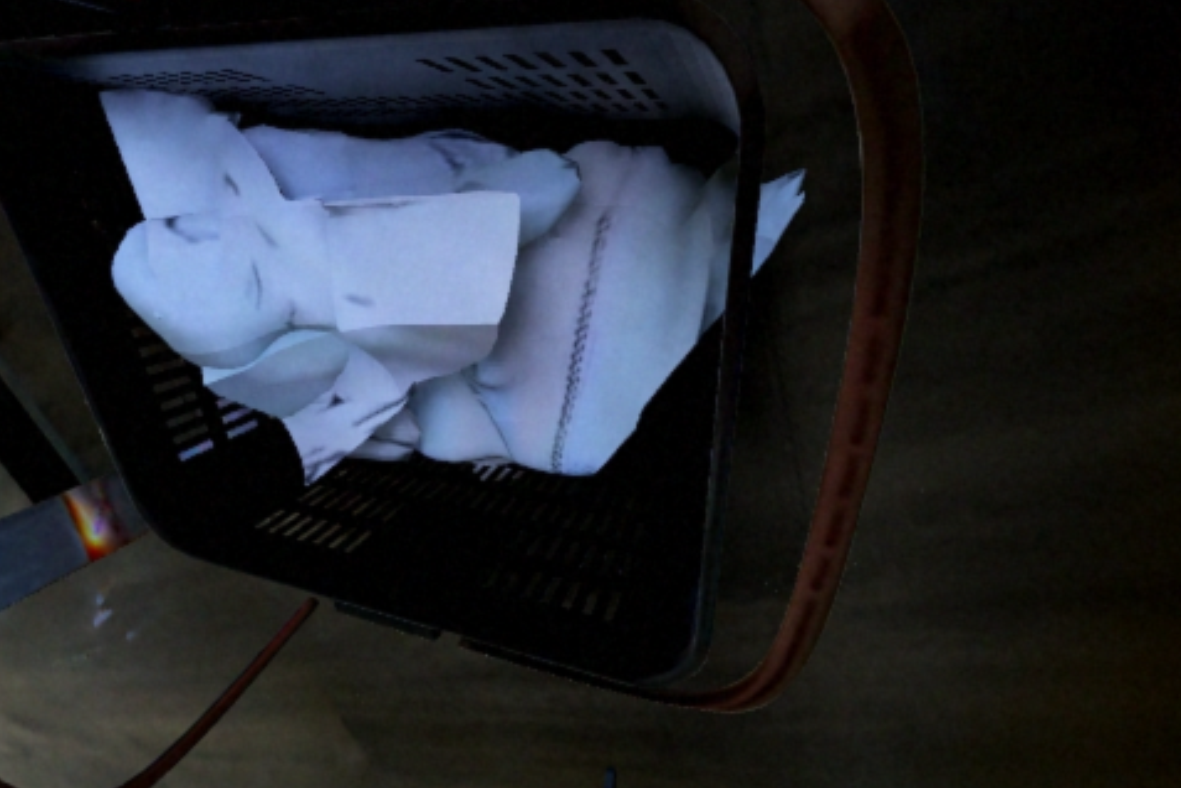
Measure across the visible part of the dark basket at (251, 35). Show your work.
True size: about 25.9 cm
Opposite edges: (440, 2), (448, 631)
Size in pixels = sqrt((448 - 440)^2 + (631 - 2)^2) = 629 px
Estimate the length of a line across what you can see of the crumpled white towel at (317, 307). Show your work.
True size: about 19.3 cm
Opposite edges: (297, 450), (342, 133)
Size in pixels = sqrt((342 - 297)^2 + (450 - 133)^2) = 320 px
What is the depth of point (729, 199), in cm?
27.5
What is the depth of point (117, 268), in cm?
29.6
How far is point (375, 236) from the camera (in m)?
0.276
